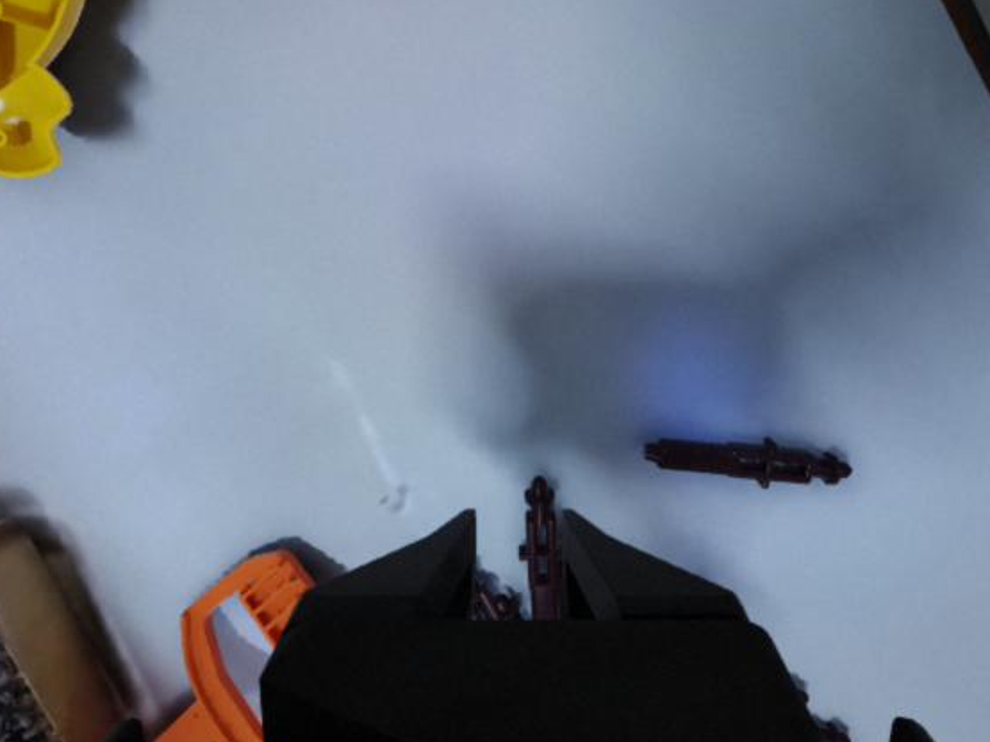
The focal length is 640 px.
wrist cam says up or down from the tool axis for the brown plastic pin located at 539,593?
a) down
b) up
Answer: a
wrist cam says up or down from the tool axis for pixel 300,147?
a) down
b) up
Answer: b
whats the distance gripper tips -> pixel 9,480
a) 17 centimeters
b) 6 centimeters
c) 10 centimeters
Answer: a
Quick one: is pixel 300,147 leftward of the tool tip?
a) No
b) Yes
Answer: b
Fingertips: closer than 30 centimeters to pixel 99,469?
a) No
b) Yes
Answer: b
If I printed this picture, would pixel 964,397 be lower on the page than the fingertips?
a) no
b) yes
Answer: a
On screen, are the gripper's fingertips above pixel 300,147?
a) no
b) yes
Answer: a
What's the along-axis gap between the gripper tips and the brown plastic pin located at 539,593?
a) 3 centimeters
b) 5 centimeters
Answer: a
